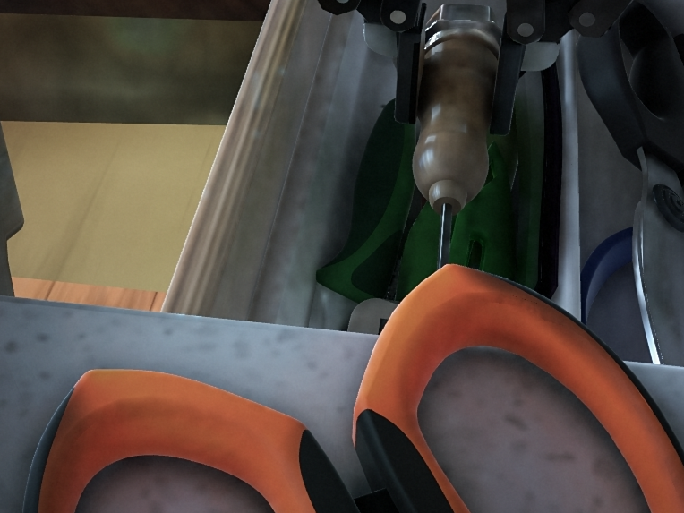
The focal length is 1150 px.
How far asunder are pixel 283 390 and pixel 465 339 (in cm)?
3.0

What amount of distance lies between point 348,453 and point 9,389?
0.183 ft

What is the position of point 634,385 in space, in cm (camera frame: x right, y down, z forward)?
(4.3, 1.9, 16.7)

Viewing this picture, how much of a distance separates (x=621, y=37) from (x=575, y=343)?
1.159 ft

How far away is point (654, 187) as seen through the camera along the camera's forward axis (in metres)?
0.40

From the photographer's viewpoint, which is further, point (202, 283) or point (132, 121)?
point (132, 121)

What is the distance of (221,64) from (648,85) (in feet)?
0.98

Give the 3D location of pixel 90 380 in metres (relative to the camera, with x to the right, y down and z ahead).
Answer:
(-0.036, 0.018, 0.166)

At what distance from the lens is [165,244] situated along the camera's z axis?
5.066 feet

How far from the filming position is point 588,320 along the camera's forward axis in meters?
0.40

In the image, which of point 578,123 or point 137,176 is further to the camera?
point 137,176

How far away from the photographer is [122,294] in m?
1.47

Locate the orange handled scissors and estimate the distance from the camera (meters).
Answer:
[90,424], 0.161 meters

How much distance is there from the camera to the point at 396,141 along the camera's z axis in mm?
458

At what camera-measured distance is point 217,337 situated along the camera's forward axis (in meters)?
0.19

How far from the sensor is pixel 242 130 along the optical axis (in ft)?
1.15

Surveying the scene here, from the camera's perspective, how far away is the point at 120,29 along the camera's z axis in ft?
2.17

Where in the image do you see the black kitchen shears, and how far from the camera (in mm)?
(653, 121), 420 mm

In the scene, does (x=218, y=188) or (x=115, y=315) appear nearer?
(x=115, y=315)
